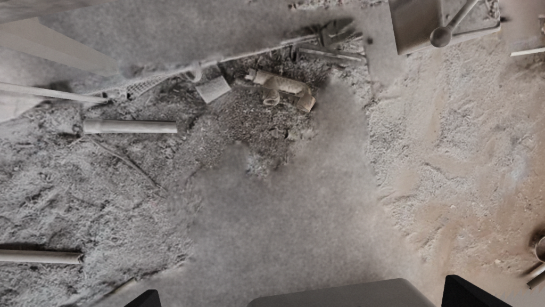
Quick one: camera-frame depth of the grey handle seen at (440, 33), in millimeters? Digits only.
382
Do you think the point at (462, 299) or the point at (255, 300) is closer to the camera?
point at (462, 299)
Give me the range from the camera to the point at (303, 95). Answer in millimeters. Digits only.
921
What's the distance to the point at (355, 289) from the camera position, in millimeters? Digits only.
950
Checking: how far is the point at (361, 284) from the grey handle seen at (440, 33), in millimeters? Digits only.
780
